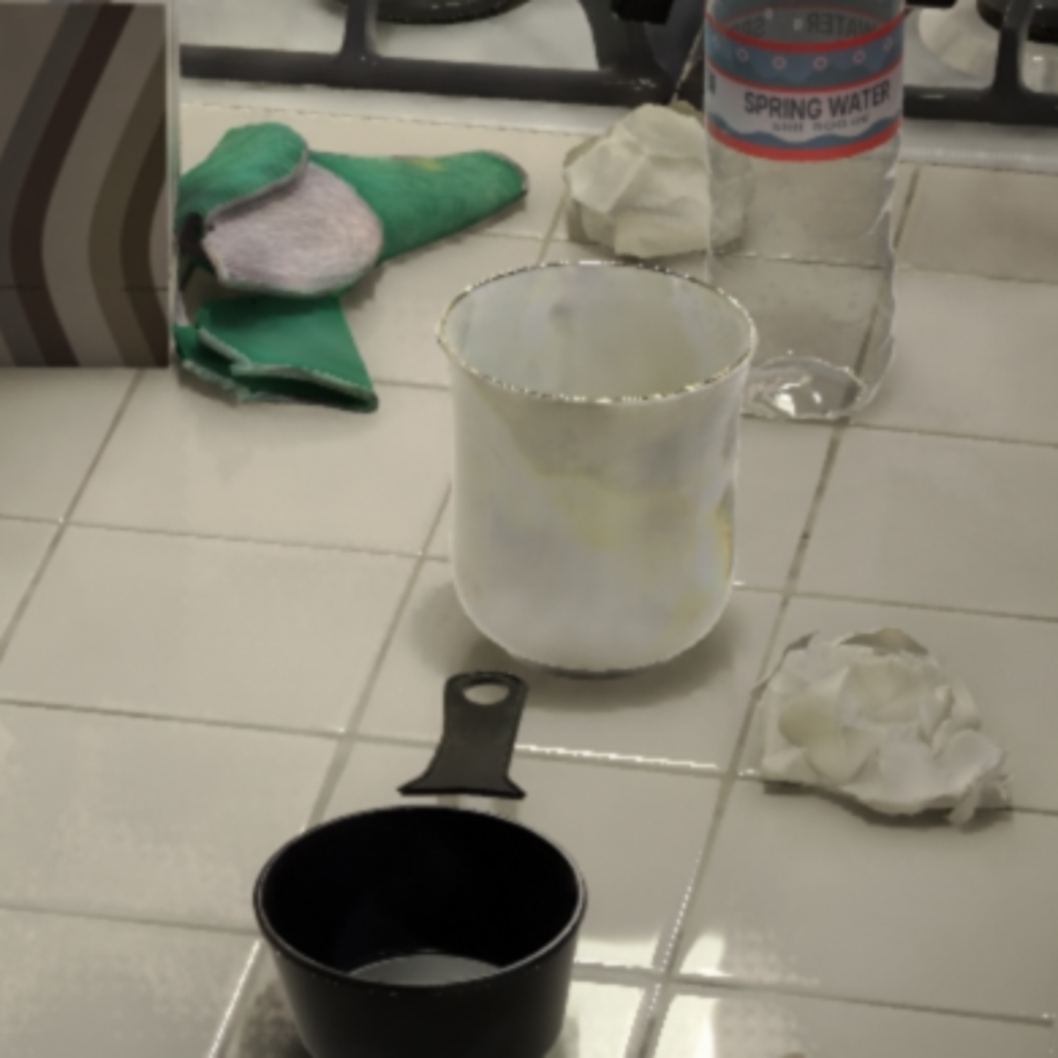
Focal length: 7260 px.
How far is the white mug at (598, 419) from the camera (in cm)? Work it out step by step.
Physical size ≈ 12.6 cm
Edge pixels: (598, 261), (598, 679)
Apparent size = 679 - 261 = 418 px
Distance = focal length * physical size / apparent size = 7260 * 12.6 / 418 = 218.8 cm
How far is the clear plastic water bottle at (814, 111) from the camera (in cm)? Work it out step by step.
Physical size ≈ 6.0 cm
Edge pixels: (705, 111), (902, 111)
Apparent size = 902 - 705 = 197 px
Distance = focal length * physical size / apparent size = 7260 * 6.0 / 197 = 221.1 cm
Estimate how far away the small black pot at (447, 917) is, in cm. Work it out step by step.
Physical size ≈ 8.4 cm
Edge pixels: (261, 931), (579, 931)
Apparent size = 579 - 261 = 318 px
Distance = focal length * physical size / apparent size = 7260 * 8.4 / 318 = 191.8 cm
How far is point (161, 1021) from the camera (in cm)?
197.0
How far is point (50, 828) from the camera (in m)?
2.061
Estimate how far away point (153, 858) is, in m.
2.046
